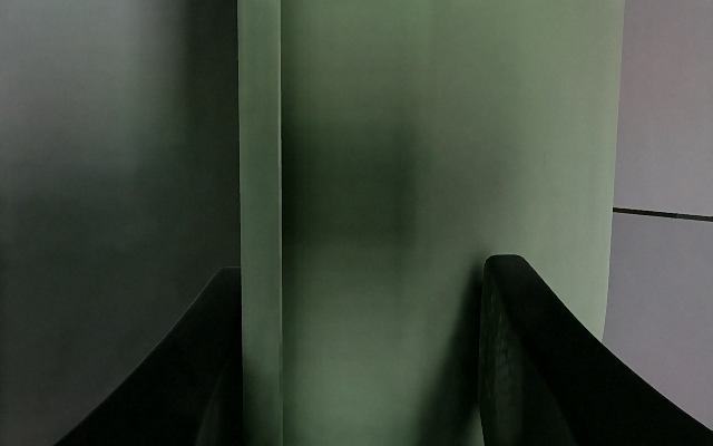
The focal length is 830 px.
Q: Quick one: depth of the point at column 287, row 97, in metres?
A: 0.086 metres.
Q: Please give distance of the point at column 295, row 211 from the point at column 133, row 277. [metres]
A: 0.072 metres.
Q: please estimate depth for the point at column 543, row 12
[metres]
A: 0.146 metres.
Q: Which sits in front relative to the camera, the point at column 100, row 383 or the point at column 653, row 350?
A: The point at column 100, row 383.
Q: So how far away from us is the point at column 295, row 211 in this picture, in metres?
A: 0.088 metres.
